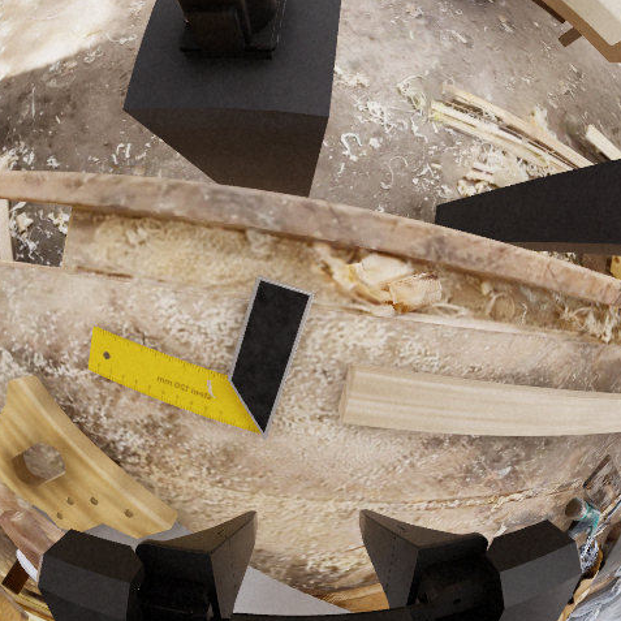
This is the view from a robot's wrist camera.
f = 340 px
Question: Find the real distance, not the image one, between the light wooden strip at pixel (576,414) and the handsaw at pixel (72,494).
Answer: approx. 40 centimeters

Question: Distance from camera to the surface at (505,192) minus distance to the handsaw at pixel (72,494): what is it?
Answer: approx. 51 centimeters

Question: The surface at (214,83) nearer to the lens than the surface at (452,557)?
Answer: no

Question: Compute the depth of the light wooden strip at pixel (576,414) in camera coordinates.
Answer: approx. 21 centimeters

Question: Could you estimate how far the surface at (20,538) is from the camera?
Answer: approx. 18 centimeters

Question: I'd like to know the distance between the surface at (206,123) and the surface at (452,557).
Answer: approx. 28 centimeters

Question: How far are the surface at (505,192) and the surface at (20,538) from each other?
Answer: approx. 104 centimeters

